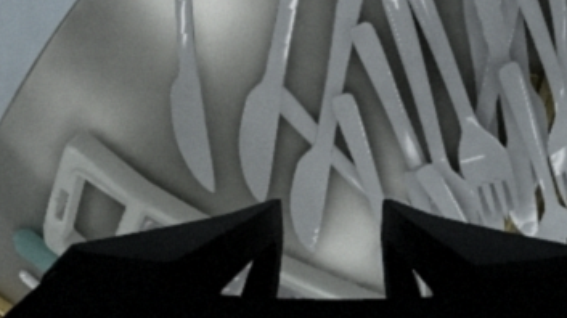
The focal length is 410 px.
Query: What's the forward offset of the white knife at (187,137) from the fingertips along the tool axis?
Result: About 93mm.
Query: Work out how far the white framed grater at (79,151) is from the camera's viewpoint.
Result: About 199mm.
Query: Are the gripper and the white knife at (187,137) aligned to within 50mm? Return a boolean.
Result: False
Query: In camera terms, does the TCP go up or down to point at the spot at pixel (293,277)?
Result: Down.
Query: How much more must the gripper move forward for its fingers to be level with the spot at pixel (503,207)?
Result: About 81mm.
Query: depth of the spot at pixel (293,277)
Result: About 238mm.
Query: Please check if the fingers are aligned to the spot at pixel (503,207) within 50mm. Return a boolean.
Result: False
